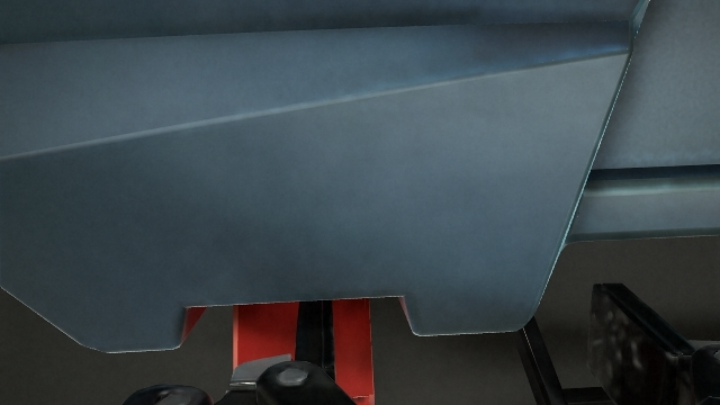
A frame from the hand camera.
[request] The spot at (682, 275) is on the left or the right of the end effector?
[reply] right
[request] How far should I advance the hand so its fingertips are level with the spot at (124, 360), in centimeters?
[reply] 6 cm
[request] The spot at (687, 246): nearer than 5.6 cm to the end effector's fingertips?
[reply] nope
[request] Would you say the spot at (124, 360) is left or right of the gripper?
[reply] left
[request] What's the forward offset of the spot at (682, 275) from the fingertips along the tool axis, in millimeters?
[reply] 63 mm
